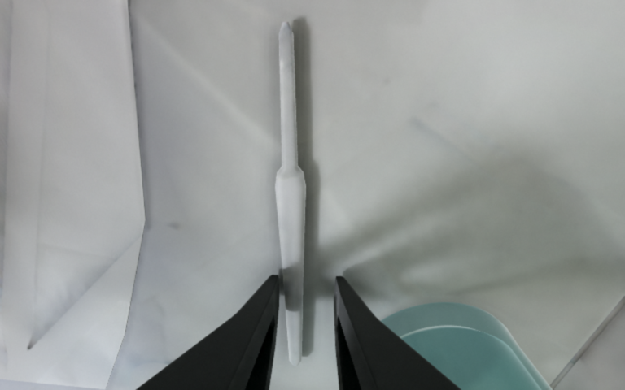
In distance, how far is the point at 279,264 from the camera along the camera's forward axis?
0.371 feet

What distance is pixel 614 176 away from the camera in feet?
0.32

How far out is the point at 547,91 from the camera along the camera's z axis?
3.39 inches

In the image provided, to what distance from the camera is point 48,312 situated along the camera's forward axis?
122 mm

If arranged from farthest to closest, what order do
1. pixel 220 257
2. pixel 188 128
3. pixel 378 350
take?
pixel 220 257 > pixel 188 128 > pixel 378 350

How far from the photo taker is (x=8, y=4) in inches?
2.94

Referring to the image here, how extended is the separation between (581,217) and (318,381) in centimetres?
13.3

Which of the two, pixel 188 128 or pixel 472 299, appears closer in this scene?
pixel 188 128

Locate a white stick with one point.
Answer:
[292, 178]

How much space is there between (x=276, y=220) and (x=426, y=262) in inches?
2.38

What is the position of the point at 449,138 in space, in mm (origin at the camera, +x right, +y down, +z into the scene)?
(43, -18, 92)

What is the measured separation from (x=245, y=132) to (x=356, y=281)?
0.236ft

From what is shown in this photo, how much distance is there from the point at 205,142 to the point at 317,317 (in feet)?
0.28

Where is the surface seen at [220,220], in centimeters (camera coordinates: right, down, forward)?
(-3.3, 0.9, 10.4)

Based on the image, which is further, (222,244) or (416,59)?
(222,244)

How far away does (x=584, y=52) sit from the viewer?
0.08 m

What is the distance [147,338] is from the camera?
13.1 cm

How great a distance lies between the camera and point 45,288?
117 millimetres
